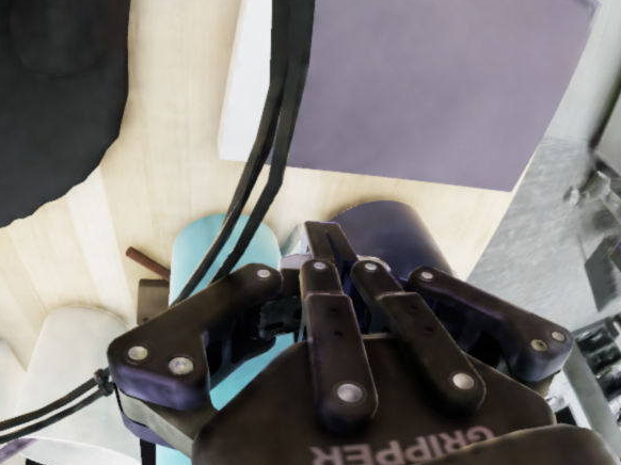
How far from the camera would you say the reddish-brown stick is, in millimeters? Digits only. -> 256
Fingertip proximity: the surface at column 590, row 6 or the surface at column 99, row 96? -> surface at column 99, row 96
Left of the end effector or right of it, where's the reddish-brown stick? -> left
My hand camera: how far up or down to the reddish-brown stick from my aim, in millimeters? Digits only. Count up as positive. -> -54
